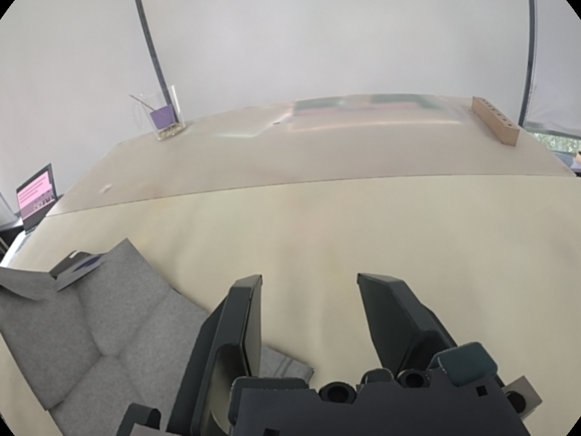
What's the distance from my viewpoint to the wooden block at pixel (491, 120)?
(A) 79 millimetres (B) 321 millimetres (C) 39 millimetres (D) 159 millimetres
B
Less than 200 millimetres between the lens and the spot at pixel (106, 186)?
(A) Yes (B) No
B
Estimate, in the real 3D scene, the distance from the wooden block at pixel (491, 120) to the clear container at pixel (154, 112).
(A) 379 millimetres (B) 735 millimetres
B
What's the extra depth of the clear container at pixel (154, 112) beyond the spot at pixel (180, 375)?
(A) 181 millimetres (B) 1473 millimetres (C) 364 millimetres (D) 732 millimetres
C
